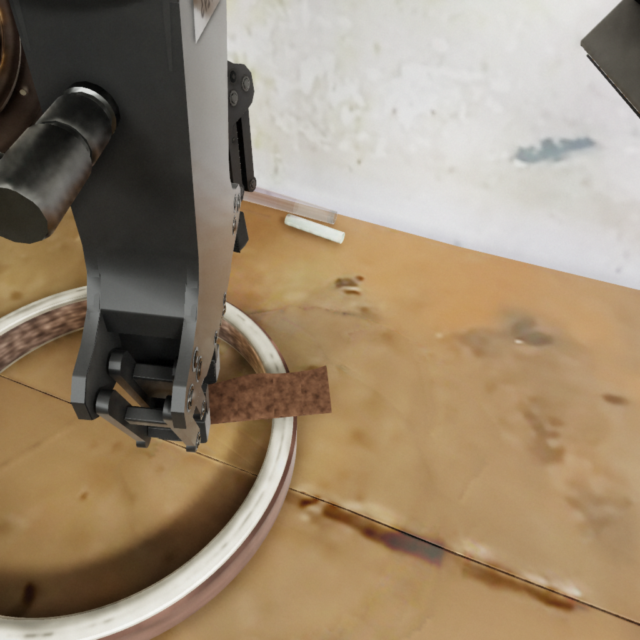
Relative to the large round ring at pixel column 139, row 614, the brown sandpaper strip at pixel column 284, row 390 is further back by 3.8 cm.
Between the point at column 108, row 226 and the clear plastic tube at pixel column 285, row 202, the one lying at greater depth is the clear plastic tube at pixel column 285, row 202.
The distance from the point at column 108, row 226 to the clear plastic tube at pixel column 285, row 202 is 23.4 cm.
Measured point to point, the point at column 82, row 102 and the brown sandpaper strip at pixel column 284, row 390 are 13.5 cm apart.
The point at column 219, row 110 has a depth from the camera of 11.4 cm.
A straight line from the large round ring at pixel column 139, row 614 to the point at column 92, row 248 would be 11.9 cm long.
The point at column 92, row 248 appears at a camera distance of 10.7 cm.
